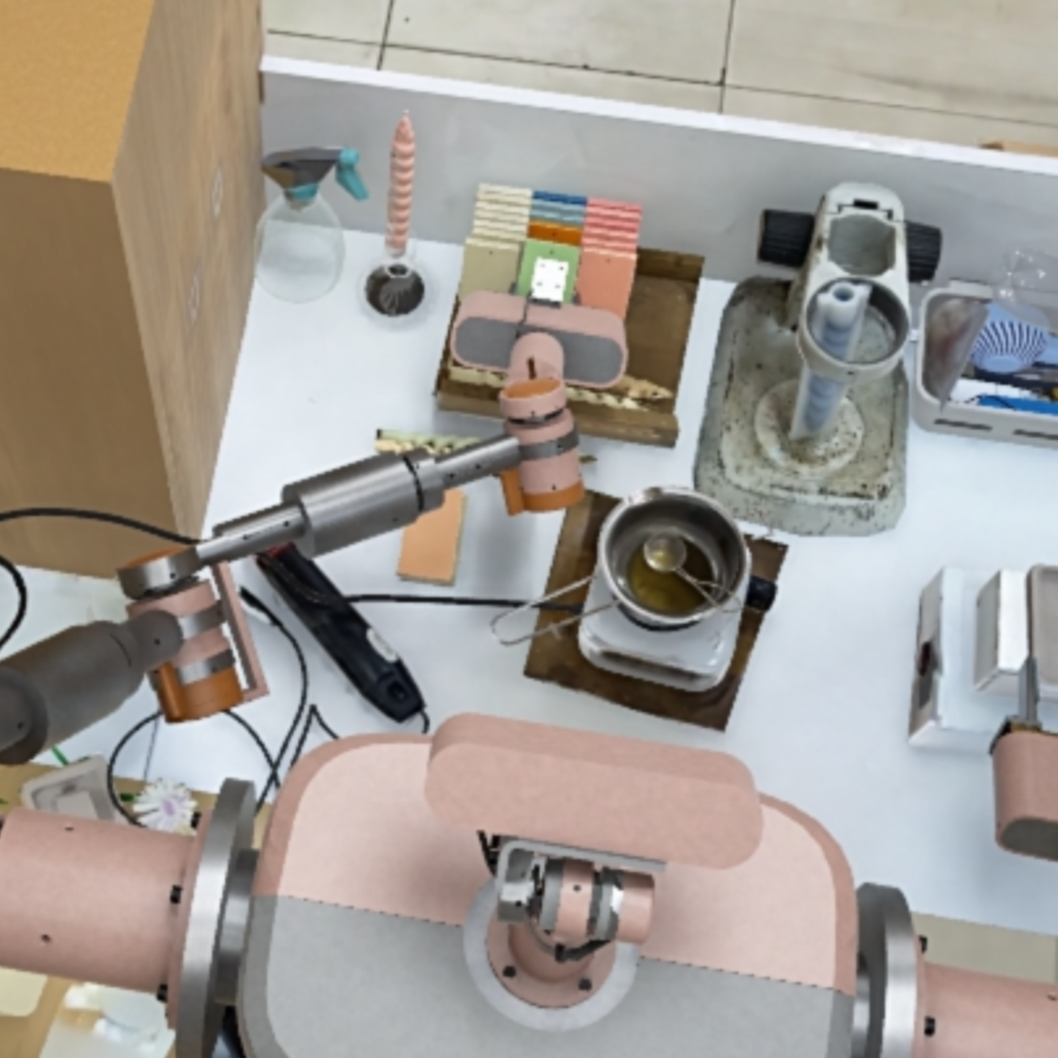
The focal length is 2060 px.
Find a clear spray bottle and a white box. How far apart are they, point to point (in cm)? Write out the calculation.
Clear spray bottle: at (315, 237), depth ~ 191.5 cm
White box: at (959, 716), depth ~ 174.7 cm
Difference across the image ~ 69.3 cm
Depth difference = 191.5 - 174.7 = 16.8 cm
Total distance = sqrt(difference across the image**2 + depth difference**2) = sqrt(69.3**2 + 16.8**2) = 71.3 cm
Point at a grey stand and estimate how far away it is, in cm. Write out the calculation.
Location: (857, 485)
Edge pixels: (792, 533), (842, 183)
Size in the image = sqrt((842 - 792)**2 + (533 - 183)**2) = 354 px
Physical size ~ 32.1 cm
Distance from the camera = focal length * physical size / size in the image = 2060 * 32.1 / 354 = 186.8 cm
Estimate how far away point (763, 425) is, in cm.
190.5
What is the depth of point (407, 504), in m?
1.55
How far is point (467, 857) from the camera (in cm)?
109.9
